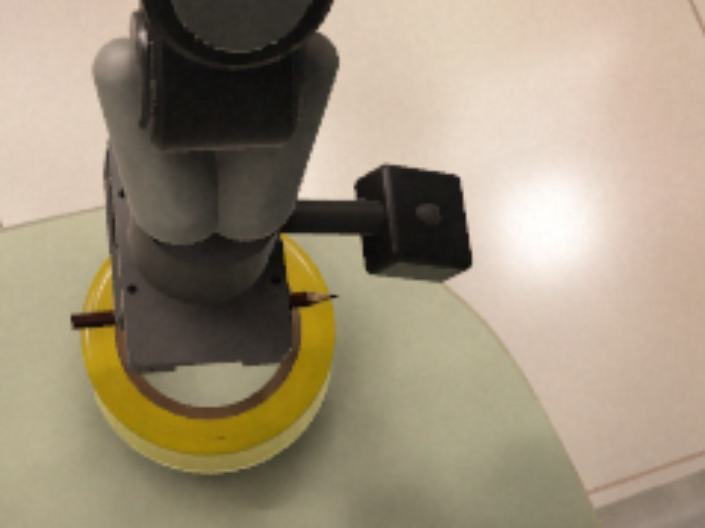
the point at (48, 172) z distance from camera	1736 mm
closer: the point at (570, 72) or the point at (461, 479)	the point at (461, 479)
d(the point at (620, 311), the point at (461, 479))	838 mm
